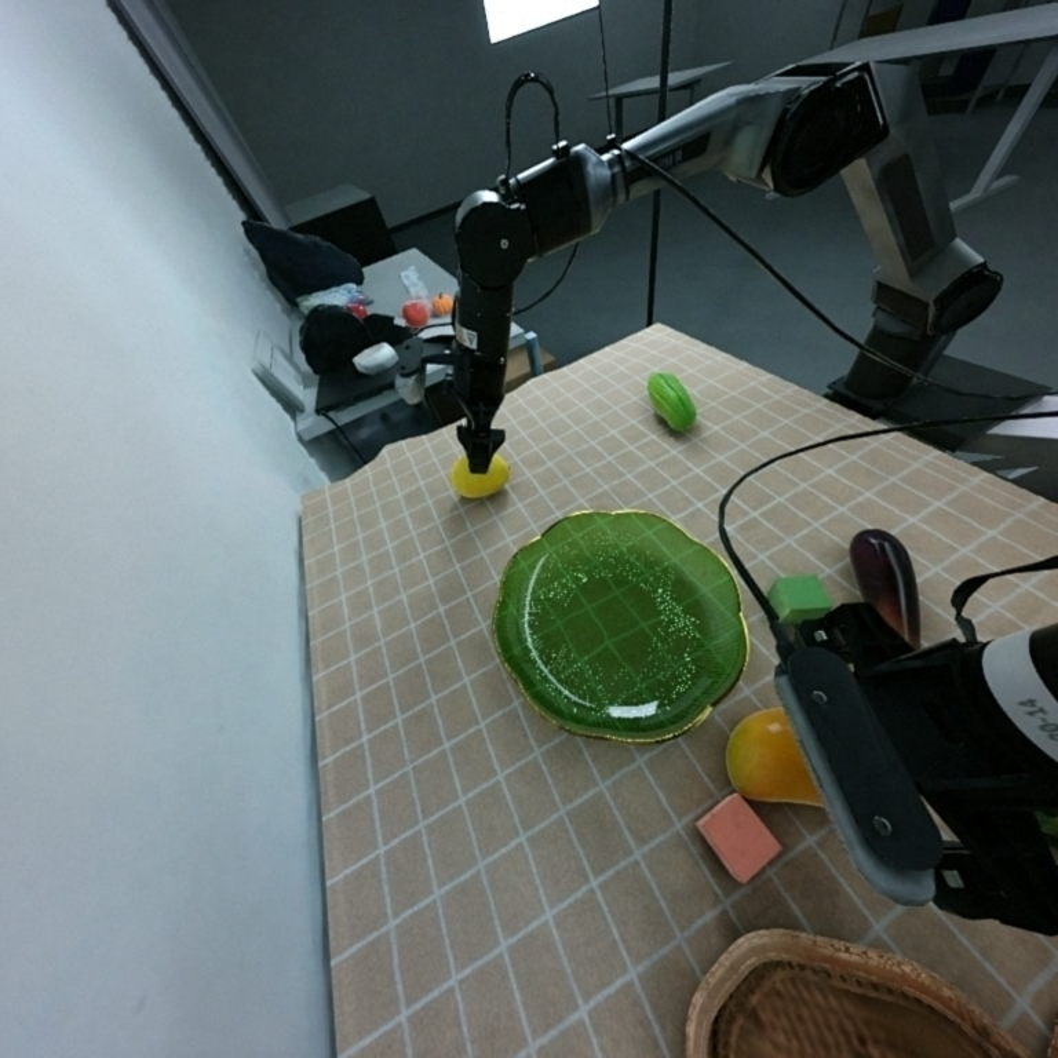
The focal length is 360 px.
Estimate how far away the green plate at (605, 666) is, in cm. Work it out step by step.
Actual size ≈ 24.5 cm
Edge pixels: (492, 627), (748, 627)
Size in pixels = 748 − 492 = 256 px
Depth = focal length × actual size / size in pixels = 360 × 24.5 / 256 = 34.5 cm
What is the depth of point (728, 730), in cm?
30.9
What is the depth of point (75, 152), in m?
0.55
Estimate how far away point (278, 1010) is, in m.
0.25
